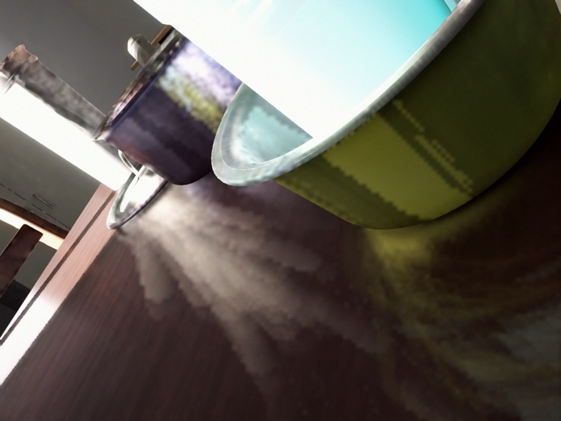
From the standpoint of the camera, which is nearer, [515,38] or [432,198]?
[515,38]

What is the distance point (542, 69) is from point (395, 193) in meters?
0.053

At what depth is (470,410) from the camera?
128 millimetres

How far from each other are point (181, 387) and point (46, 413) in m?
0.184

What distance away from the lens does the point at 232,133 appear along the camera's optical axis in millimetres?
207

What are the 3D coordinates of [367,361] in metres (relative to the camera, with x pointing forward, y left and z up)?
(0.164, -0.026, -0.046)

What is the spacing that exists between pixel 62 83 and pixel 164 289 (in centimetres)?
44.8

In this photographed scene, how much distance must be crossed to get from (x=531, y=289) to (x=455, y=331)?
0.023 meters

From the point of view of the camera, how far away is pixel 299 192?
0.181 meters

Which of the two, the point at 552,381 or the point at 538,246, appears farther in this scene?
the point at 538,246

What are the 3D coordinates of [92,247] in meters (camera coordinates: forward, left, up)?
(0.620, 0.217, -0.043)

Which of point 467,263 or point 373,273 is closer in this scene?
point 467,263

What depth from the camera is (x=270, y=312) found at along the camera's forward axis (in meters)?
0.226

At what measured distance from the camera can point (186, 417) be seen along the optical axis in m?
0.226

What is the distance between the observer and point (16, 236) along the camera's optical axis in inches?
37.08

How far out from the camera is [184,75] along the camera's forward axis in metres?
0.374

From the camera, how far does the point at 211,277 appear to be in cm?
29.7

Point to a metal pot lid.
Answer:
[129,202]
